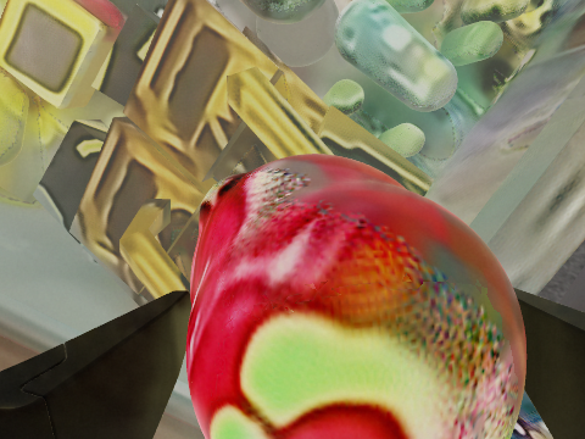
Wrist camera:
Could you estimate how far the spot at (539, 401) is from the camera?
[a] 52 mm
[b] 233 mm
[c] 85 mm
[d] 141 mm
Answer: [c] 85 mm
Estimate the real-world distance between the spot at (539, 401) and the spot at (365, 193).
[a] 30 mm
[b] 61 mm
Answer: [b] 61 mm
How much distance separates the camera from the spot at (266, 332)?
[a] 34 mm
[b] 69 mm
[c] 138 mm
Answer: [b] 69 mm
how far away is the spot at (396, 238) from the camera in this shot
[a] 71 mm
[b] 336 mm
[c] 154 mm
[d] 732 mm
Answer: [a] 71 mm
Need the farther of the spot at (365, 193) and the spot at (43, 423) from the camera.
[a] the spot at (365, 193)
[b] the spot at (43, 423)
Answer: [a] the spot at (365, 193)
